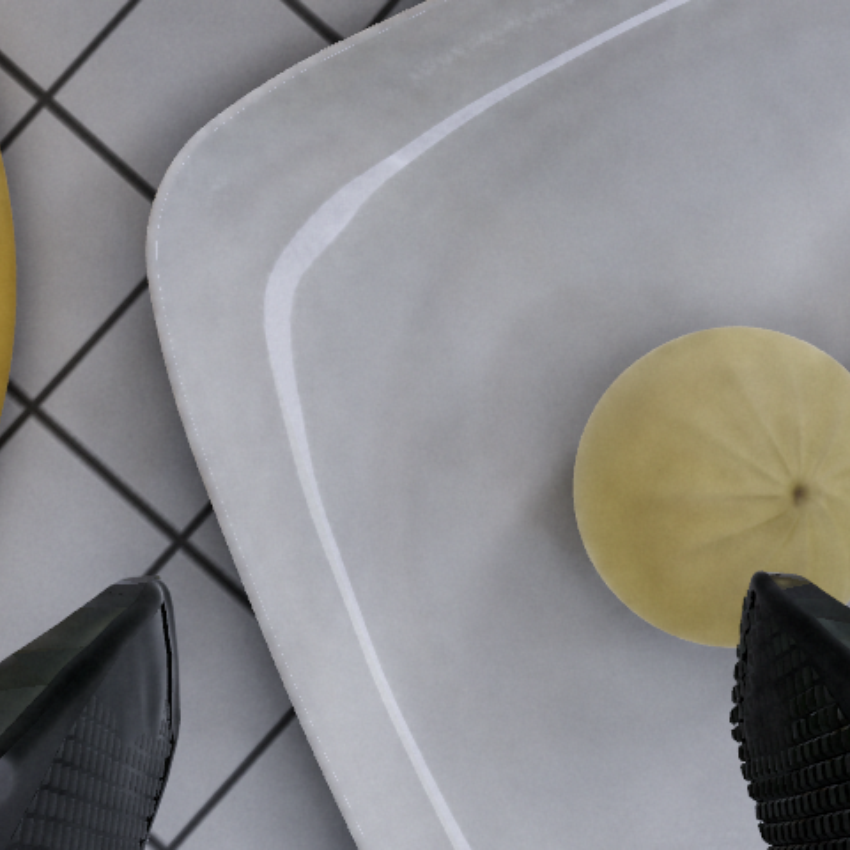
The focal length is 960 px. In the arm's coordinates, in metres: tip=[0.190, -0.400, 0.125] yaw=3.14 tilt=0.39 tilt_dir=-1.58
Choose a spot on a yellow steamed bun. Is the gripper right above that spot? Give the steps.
Yellow steamed bun: at (734, 455)
Going straight down, the gripper lands at: (445, 564)
Offset right in the picture ≈ 0.043 m
Offset up in the picture ≈ 0.022 m
Picture right, in the arm's axes = (cos(yaw), sin(yaw)) = (cos(3.14), sin(3.14)) = (-1.000, 0.002)
Picture up, in the arm's axes = (-sin(yaw), cos(yaw)) = (-0.002, -1.000)
Move = offset right * picture right + offset up * picture up = 0.043 * (-1.000, 0.002) + 0.022 * (-0.002, -1.000) = (-0.043, -0.022) m
Target = tip + move = (0.190, -0.400) + (-0.043, -0.022) = (0.147, -0.422) m
Distance to move = sqrt((-0.043)^2 + (-0.022)^2) = 0.048 m
Lined up (within 0.02 m)? 0.048 >= 0.02, so no
